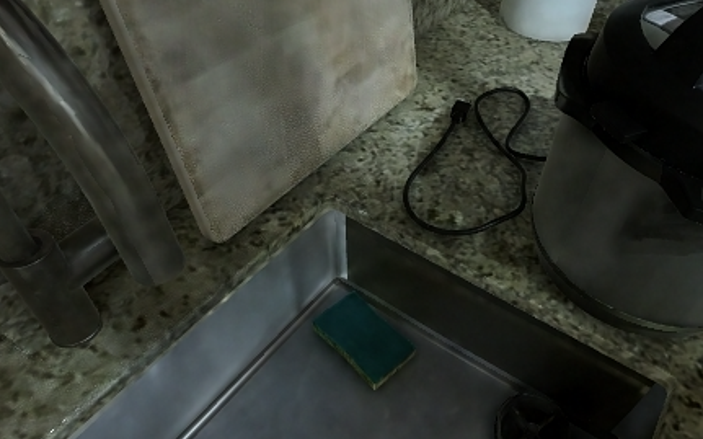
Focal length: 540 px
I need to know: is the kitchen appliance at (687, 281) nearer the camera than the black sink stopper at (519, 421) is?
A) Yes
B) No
A) Yes
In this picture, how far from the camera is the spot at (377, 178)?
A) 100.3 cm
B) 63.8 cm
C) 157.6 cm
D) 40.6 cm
B) 63.8 cm
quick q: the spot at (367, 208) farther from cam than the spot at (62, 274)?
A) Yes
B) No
A) Yes
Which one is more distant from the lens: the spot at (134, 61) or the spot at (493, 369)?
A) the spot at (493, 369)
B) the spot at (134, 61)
A) the spot at (493, 369)
